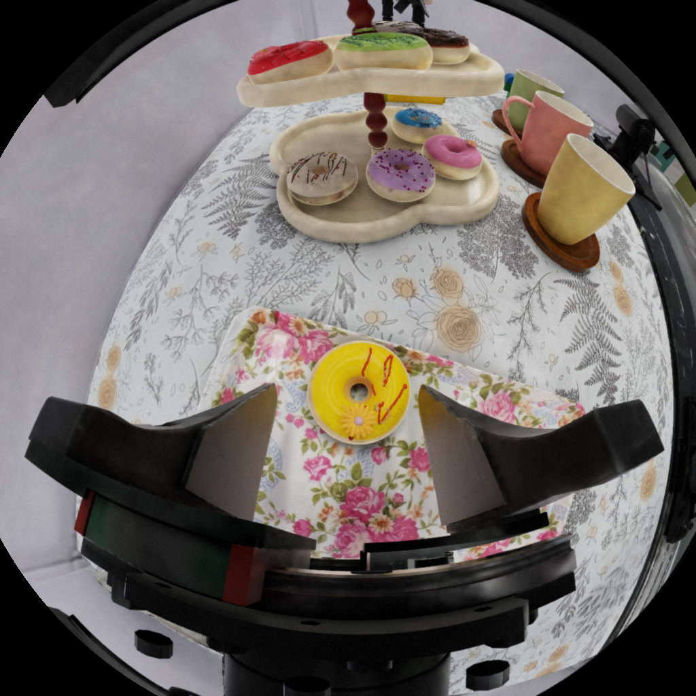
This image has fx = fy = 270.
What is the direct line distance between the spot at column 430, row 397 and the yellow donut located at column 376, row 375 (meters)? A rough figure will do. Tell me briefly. Close to 0.05 m.
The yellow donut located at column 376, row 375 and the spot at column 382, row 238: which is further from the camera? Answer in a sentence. I think the spot at column 382, row 238.
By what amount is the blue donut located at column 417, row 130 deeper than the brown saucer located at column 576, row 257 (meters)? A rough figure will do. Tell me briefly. Around 0.04 m, I think.
